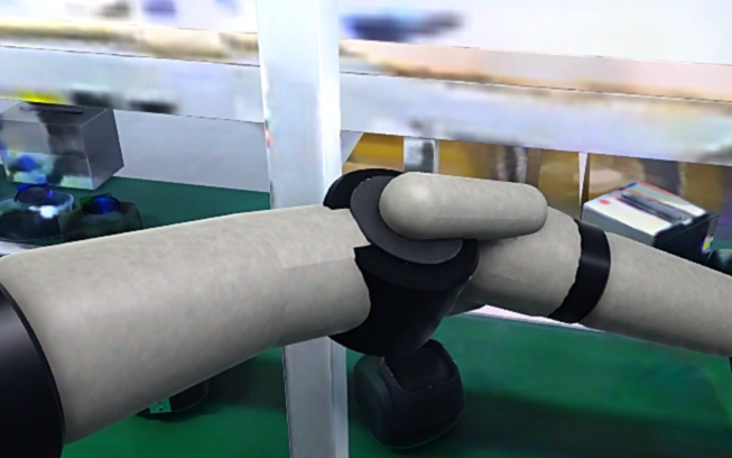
What is the depth value of the point at (37, 234)?
Answer:
About 1237mm.
What is the depth value of the black round housing at (411, 409)?
Answer:
About 782mm.
What is the depth value of the point at (645, 122)?
Answer:
About 855mm.
What is the depth value of the point at (343, 198)?
Answer:
About 382mm.
What is the depth value of the point at (363, 399)?
Answer:
About 844mm.
